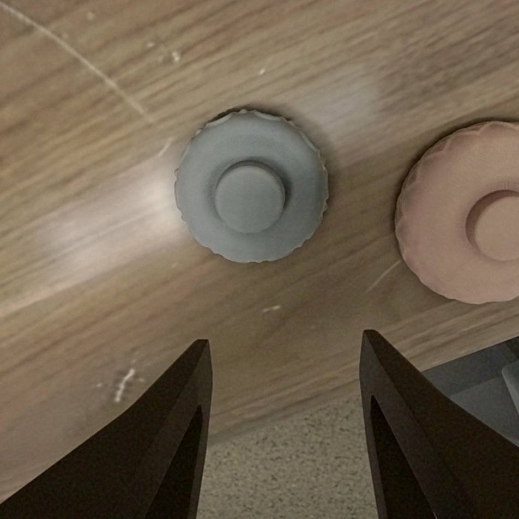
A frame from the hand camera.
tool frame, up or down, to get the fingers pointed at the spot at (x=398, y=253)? down
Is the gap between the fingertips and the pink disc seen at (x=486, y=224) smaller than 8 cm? nope
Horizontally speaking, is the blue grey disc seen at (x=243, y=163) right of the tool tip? nope
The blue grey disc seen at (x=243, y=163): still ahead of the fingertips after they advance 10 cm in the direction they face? nope
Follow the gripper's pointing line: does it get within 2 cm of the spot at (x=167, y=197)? nope
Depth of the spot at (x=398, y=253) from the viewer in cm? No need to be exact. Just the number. 20
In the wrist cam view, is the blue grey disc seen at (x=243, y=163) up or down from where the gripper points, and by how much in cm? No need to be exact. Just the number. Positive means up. 2
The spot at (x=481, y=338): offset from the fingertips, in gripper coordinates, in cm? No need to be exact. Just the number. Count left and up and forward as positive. [-9, -7, 8]
